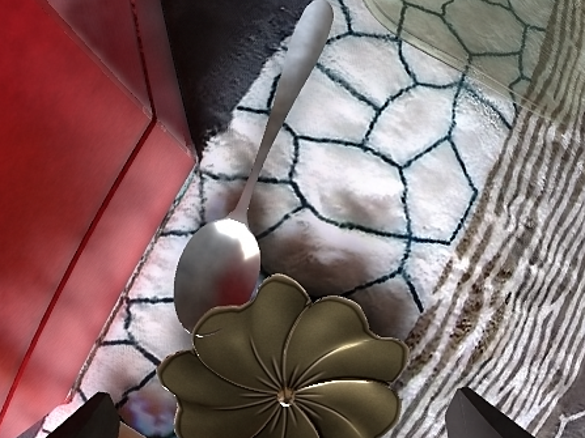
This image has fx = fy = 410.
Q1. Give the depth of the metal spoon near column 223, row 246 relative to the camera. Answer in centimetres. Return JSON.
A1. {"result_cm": 13.5}

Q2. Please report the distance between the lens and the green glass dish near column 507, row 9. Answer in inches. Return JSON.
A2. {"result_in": 5.7}

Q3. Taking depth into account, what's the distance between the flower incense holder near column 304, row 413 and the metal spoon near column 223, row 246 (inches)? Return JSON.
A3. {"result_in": 2.6}

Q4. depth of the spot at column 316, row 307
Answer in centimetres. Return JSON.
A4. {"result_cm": 13.0}

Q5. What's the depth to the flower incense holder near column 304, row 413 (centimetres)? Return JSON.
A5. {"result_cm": 13.3}

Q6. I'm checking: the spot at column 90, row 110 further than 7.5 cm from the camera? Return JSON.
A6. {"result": false}

